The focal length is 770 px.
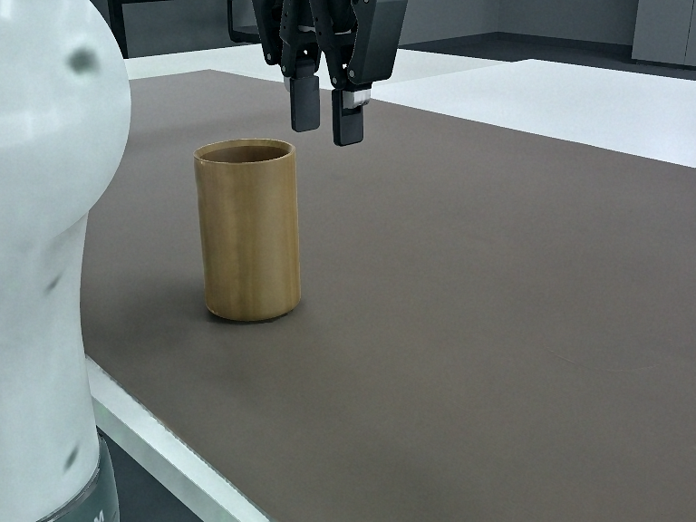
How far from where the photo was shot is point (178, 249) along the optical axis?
0.78 metres

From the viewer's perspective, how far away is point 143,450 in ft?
1.61

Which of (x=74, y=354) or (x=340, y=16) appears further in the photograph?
(x=340, y=16)

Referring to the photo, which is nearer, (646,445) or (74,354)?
(74,354)

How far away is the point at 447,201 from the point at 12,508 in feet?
2.14

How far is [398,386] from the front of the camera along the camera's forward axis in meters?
0.54

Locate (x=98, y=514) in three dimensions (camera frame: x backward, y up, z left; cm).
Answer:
(-37.4, -12.2, 12.1)

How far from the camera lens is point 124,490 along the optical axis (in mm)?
1573

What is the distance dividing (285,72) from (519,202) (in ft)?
1.45

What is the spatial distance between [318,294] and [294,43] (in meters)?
0.23

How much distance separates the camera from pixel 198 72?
5.883 feet

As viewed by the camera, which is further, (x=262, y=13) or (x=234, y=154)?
(x=234, y=154)

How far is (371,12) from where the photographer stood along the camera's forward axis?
0.45 m

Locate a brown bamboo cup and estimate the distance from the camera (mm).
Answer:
(254, 246), 602 mm

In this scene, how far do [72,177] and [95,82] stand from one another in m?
0.03

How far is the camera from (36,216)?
0.24 meters

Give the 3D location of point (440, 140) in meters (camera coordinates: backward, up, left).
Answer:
(-1.169, 0.182, -0.140)

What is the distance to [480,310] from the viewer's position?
2.114 feet
